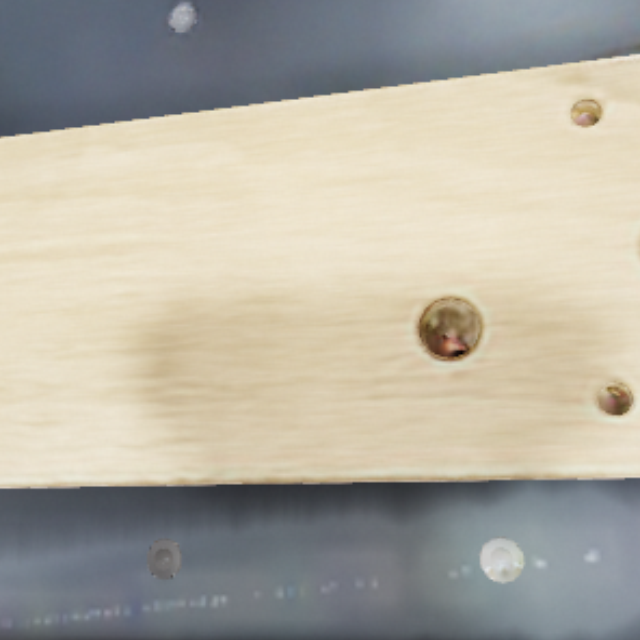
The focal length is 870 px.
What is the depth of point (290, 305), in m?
0.20
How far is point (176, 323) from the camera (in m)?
0.20
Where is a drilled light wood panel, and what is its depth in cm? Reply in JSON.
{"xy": [524, 269], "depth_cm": 18.7}
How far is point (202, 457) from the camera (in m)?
0.20
